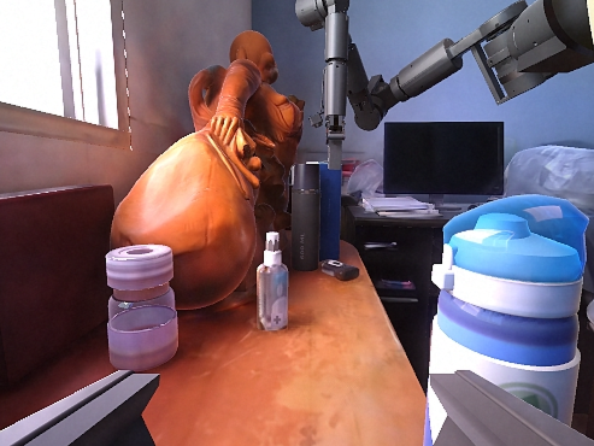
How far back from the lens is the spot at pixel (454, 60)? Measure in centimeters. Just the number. 66.2
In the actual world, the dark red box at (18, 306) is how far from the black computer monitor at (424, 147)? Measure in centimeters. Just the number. 135.0
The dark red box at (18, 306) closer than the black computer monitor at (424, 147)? yes
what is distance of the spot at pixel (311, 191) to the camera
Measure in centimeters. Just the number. 69.8
